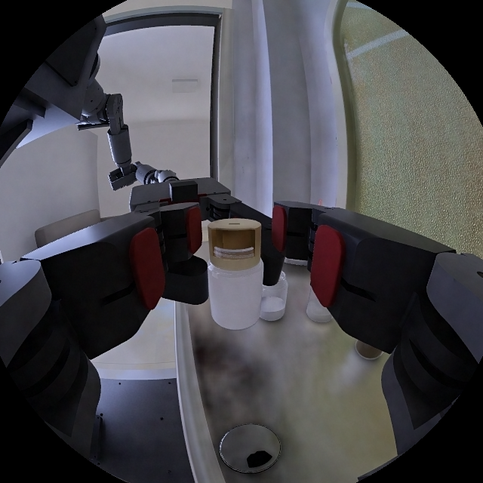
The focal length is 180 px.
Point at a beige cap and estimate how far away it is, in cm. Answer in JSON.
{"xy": [246, 237], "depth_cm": 14.7}
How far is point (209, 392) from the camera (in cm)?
16.6
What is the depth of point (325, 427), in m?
0.107
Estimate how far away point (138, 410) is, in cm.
33.7
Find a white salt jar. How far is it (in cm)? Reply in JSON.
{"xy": [241, 292], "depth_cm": 15.2}
